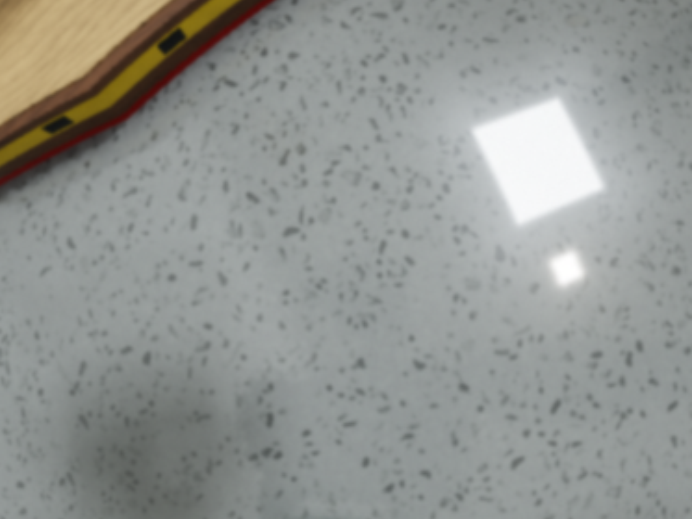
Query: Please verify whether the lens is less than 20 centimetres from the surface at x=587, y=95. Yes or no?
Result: yes
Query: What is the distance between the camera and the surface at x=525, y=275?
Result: 12.5 centimetres
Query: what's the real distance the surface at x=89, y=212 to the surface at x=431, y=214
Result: 9.9 centimetres
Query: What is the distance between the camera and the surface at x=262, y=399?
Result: 12.5 centimetres
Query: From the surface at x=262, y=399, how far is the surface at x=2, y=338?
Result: 9.1 centimetres
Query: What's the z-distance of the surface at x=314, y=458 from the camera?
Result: 12.3 centimetres
